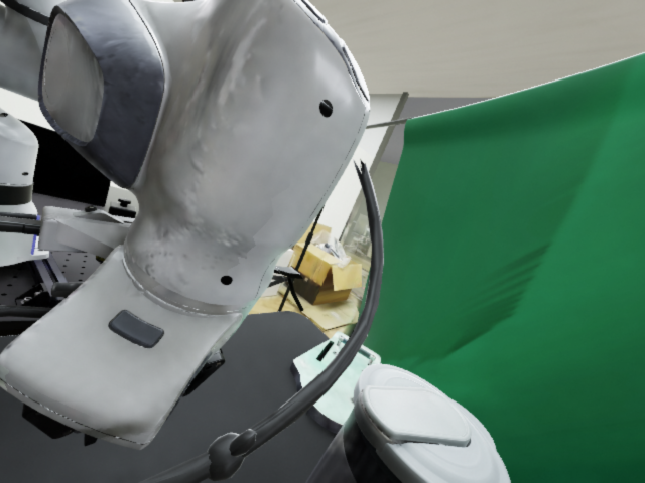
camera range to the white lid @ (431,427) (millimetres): 145
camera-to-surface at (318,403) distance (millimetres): 410
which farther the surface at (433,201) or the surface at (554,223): surface at (433,201)
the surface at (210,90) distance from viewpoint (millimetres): 85
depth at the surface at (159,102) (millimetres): 97
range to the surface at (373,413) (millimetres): 136
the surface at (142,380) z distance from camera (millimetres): 93
